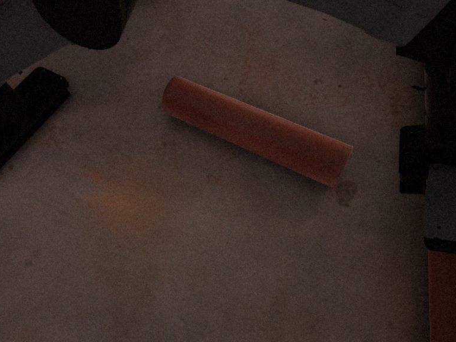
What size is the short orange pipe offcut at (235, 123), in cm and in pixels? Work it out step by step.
Actual span ≈ 25.7 cm
Opposite edges: (163, 94), (344, 167)
Apparent span = sqrt((344 - 163)^2 + (167 - 94)^2) = 195 px
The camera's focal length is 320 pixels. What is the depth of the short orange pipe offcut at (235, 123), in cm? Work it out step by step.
Depth = focal length * actual span / apparent span = 320 * 25.7 / 195 = 42.2 cm
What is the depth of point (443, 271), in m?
0.318
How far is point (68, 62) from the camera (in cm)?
57.0
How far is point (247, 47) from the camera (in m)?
0.549
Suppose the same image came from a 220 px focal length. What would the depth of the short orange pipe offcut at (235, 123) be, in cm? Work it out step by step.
Depth = focal length * actual span / apparent span = 220 * 25.7 / 195 = 29.0 cm
